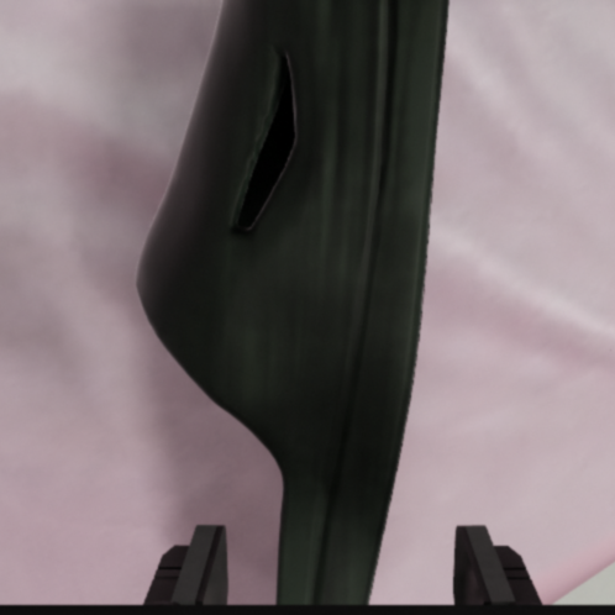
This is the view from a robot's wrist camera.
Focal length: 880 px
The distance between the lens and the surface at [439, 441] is 325 mm.
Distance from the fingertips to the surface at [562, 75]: 184 mm.
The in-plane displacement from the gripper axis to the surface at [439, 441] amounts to 38 mm to the right and 12 mm down.
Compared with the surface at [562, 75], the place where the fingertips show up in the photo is lower.
